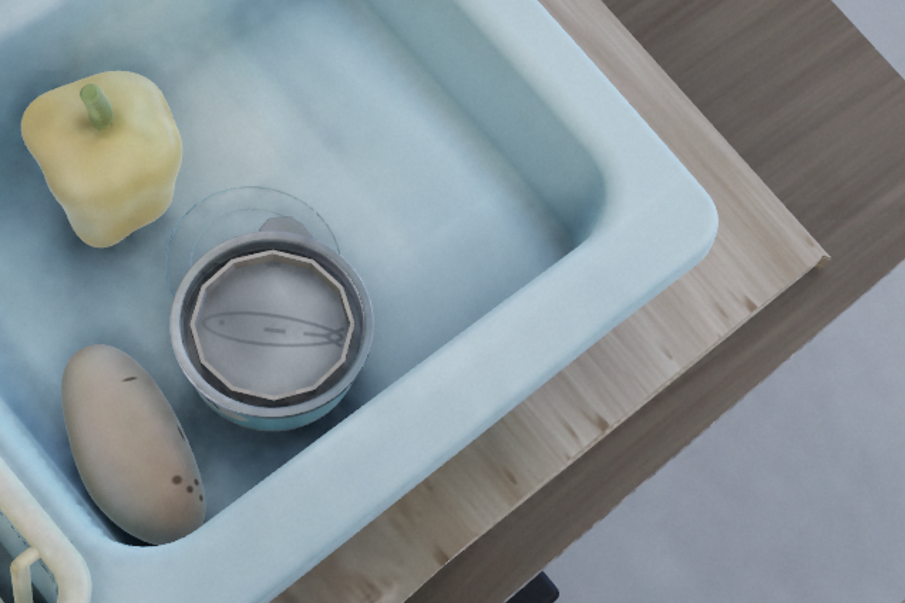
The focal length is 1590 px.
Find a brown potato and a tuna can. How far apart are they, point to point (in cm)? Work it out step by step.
Brown potato: pixel (128, 406), depth ≈ 50.9 cm
Tuna can: pixel (332, 371), depth ≈ 52.7 cm
Difference in the image plane ≈ 6.2 cm
Depth difference = 52.7 - 50.9 = 1.8 cm
Total distance = sqrt(difference in the image plane^2 + depth difference^2) = sqrt(6.2^2 + 1.8^2) = 6.5 cm
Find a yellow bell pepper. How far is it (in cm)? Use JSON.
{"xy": [111, 167], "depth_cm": 50.6}
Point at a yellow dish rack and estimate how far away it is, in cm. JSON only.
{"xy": [70, 595], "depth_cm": 45.7}
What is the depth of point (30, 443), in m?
0.505
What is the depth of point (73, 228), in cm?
54.2
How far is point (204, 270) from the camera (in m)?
0.530
